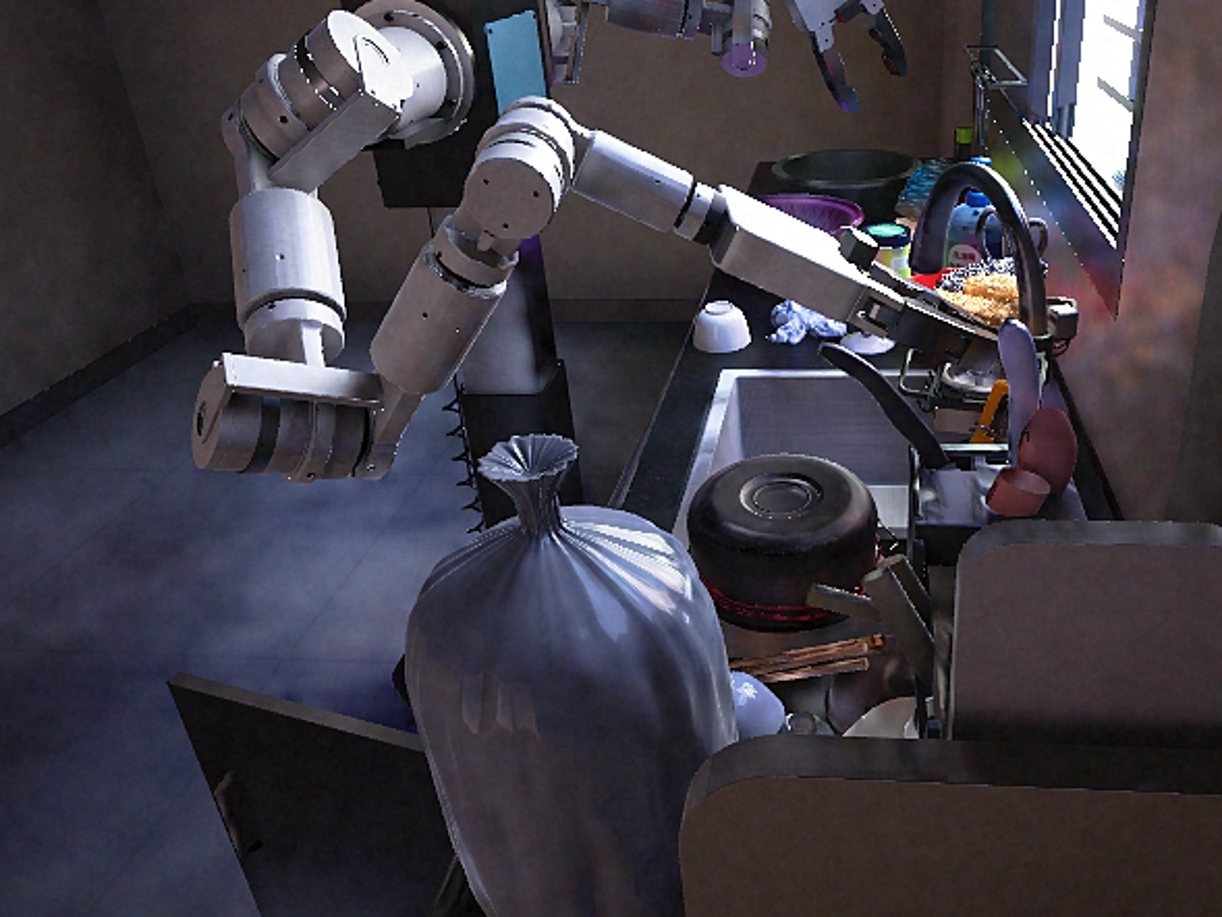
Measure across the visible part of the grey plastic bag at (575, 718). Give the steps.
Physical size ≈ 19.5 cm
Endpoints: (429, 762), (729, 672)
Apparent size = √((729 − 429)² + (762 − 672)²) = 313 px
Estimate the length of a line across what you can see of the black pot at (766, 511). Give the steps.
Physical size ≈ 21.2 cm
Endpoints: (750, 458), (830, 626)
Apparent size = √((830 − 750)² + (626 − 458)²) = 186 px
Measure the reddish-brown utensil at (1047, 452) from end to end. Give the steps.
Physical size ≈ 8.0 cm
Endpoints: (1012, 516), (1067, 417)
Apparent size = √((1067 − 1012)² + (516 − 417)²) = 113 px
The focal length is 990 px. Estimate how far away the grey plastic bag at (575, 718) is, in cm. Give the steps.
Distance from the camera = focal length × physical size / apparent size = 990 × 19.5 / 313 = 61.7 cm
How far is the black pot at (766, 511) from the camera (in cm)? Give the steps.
Distance from the camera = focal length × physical size / apparent size = 990 × 21.2 / 186 = 112.8 cm
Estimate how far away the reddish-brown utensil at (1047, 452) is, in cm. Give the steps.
Distance from the camera = focal length × physical size / apparent size = 990 × 8.0 / 113 = 70.1 cm
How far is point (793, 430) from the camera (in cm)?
160.1
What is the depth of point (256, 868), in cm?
115.0
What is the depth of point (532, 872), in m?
0.604
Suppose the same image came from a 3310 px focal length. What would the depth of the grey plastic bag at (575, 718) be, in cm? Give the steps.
Distance from the camera = focal length × physical size / apparent size = 3310 × 19.5 / 313 = 206.2 cm
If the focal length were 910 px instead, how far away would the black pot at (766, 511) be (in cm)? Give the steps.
Distance from the camera = focal length × physical size / apparent size = 910 × 21.2 / 186 = 103.7 cm
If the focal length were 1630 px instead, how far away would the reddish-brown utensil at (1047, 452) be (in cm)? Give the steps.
Distance from the camera = focal length × physical size / apparent size = 1630 × 8.0 / 113 = 115.4 cm
